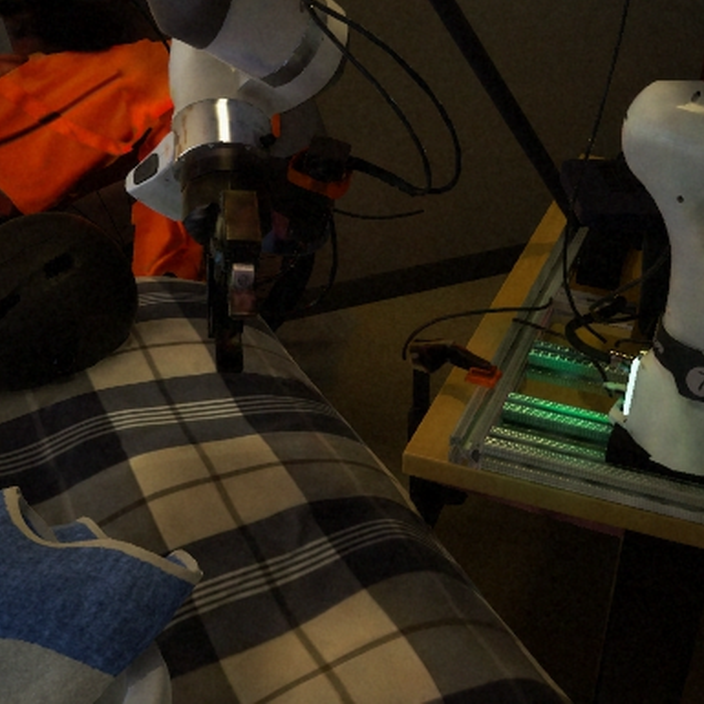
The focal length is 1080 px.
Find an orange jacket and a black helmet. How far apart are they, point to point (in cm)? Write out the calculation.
Orange jacket: pixel (101, 92), depth ≈ 176.2 cm
Black helmet: pixel (15, 304), depth ≈ 131.9 cm
Offset across the image ≈ 36.5 cm
Depth offset = 176.2 - 131.9 = 44.3 cm
Straight-line distance = √(offset across the image² + depth offset²) = √(36.5² + 44.3²) = 57.4 cm
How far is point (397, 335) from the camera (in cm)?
279.7
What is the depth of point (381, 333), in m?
2.799
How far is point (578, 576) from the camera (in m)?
2.080
